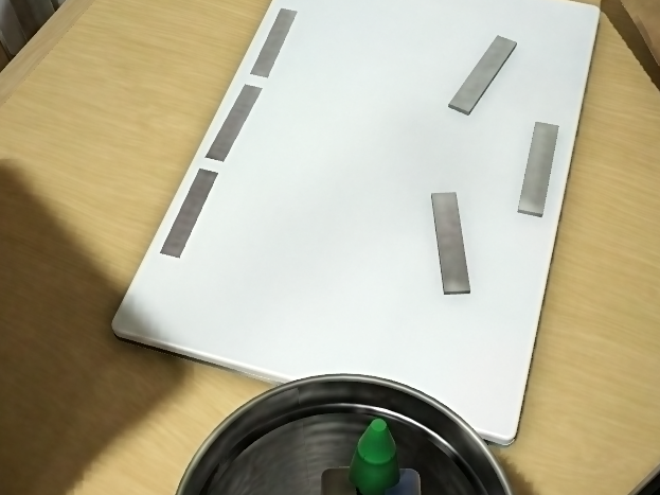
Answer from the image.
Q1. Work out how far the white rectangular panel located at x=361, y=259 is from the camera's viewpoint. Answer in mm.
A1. 448

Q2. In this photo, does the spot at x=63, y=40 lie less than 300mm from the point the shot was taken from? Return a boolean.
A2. False

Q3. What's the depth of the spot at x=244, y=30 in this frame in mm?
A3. 560

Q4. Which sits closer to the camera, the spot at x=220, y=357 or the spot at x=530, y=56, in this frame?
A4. spot at x=220, y=357

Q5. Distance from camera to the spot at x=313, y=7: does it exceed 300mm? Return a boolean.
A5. True

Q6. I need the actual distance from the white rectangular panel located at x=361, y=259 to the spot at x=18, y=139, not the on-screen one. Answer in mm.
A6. 217

